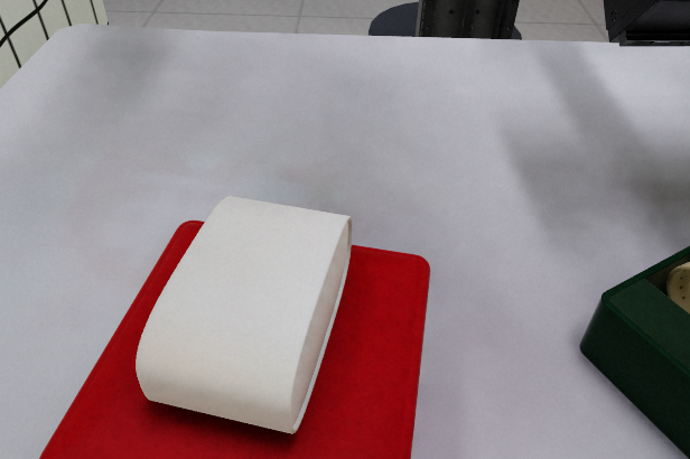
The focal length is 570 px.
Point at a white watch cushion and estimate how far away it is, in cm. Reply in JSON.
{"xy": [236, 348], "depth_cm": 14.7}
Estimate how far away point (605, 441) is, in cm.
24.4
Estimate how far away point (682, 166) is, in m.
0.392
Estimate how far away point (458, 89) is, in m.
0.468
